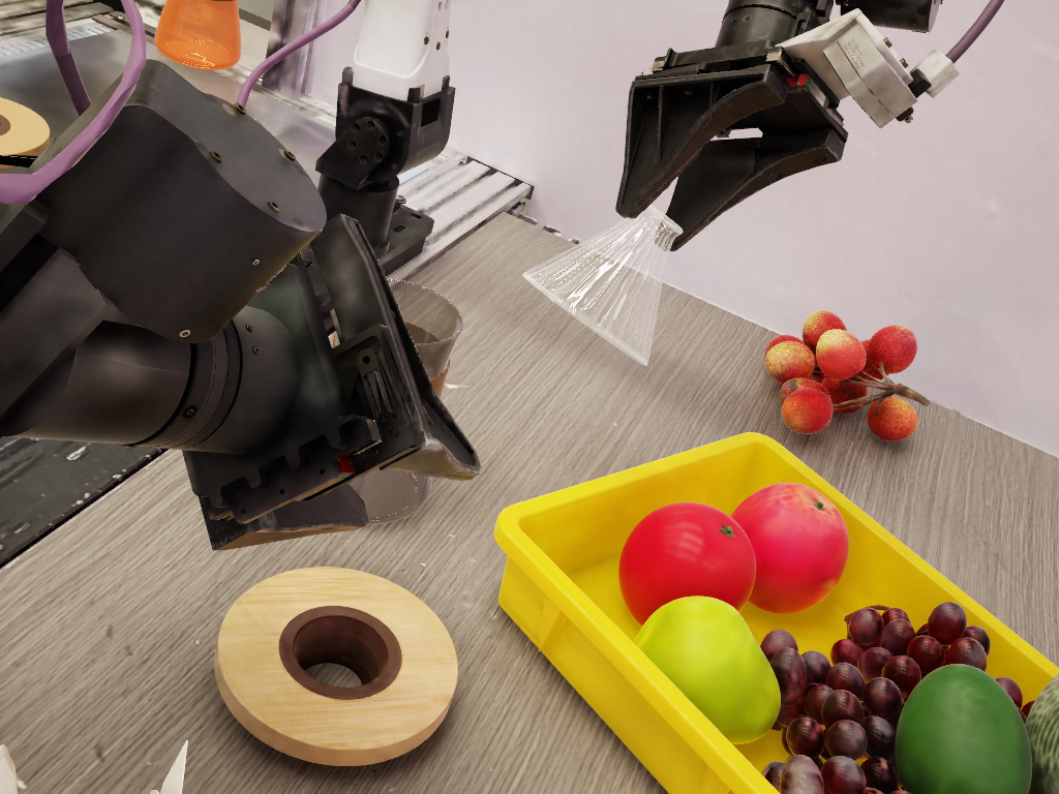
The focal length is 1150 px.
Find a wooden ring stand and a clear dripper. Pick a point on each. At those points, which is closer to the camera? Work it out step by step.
Wooden ring stand: at (426, 666), depth ≈ 58.1 cm
Clear dripper: at (628, 280), depth ≈ 68.5 cm
Comparison: 58.1 < 68.5
Answer: wooden ring stand
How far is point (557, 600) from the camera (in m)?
0.60
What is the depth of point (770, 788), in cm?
52.7
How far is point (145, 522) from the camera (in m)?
0.65
